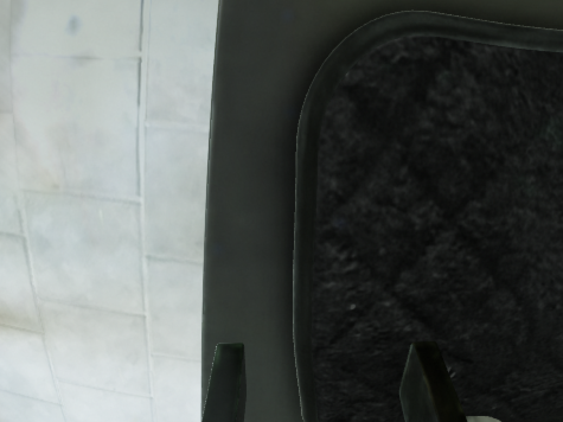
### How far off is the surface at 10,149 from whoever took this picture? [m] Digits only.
0.890

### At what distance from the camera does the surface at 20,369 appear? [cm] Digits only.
118.0

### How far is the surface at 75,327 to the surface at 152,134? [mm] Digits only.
584

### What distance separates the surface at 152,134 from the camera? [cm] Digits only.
88.5

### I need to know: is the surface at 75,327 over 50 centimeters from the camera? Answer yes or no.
Yes

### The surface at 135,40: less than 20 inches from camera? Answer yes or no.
No

